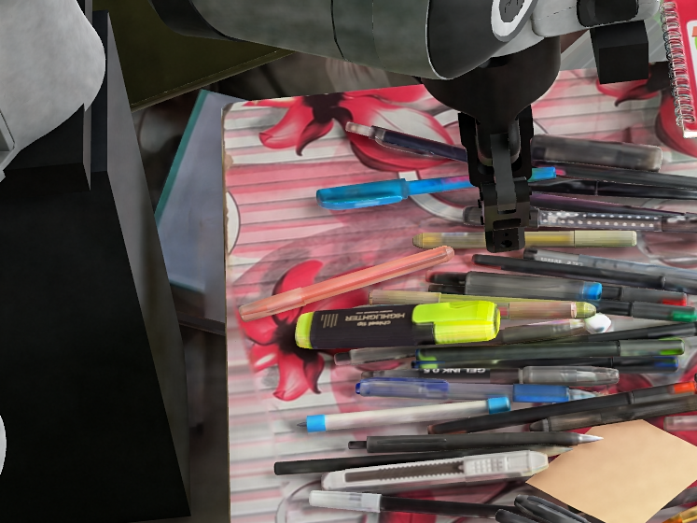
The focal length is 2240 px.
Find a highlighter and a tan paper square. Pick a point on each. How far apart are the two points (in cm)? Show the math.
Highlighter: at (391, 333), depth ≈ 132.5 cm
Tan paper square: at (635, 483), depth ≈ 125.9 cm
Offset across the image ≈ 16.4 cm
Depth offset = 132.5 − 125.9 = 6.6 cm
Distance = √(offset across the image² + depth offset²) = √(16.4² + 6.6²) = 17.7 cm
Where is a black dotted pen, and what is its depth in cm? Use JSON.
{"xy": [600, 218], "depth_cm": 138.7}
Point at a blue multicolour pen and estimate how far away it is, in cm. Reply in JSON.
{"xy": [445, 184], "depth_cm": 141.0}
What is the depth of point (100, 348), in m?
1.436
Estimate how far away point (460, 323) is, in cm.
131.9
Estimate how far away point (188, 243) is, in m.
1.669
